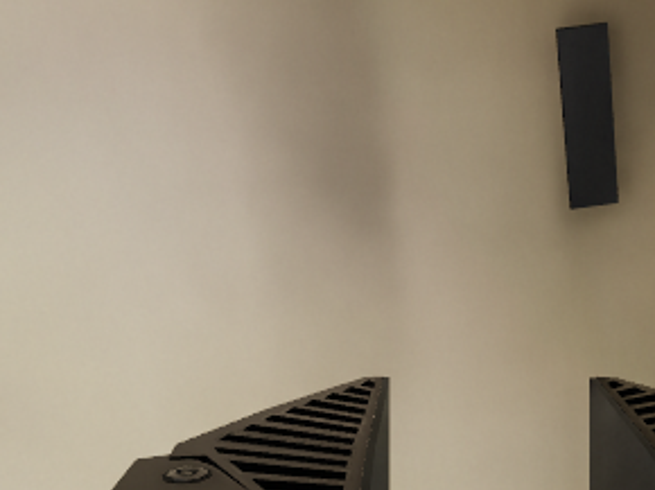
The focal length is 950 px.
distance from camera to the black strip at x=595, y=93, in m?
0.181 m

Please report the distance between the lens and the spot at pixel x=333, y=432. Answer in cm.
13.0 cm

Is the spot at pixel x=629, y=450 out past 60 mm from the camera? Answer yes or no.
Yes

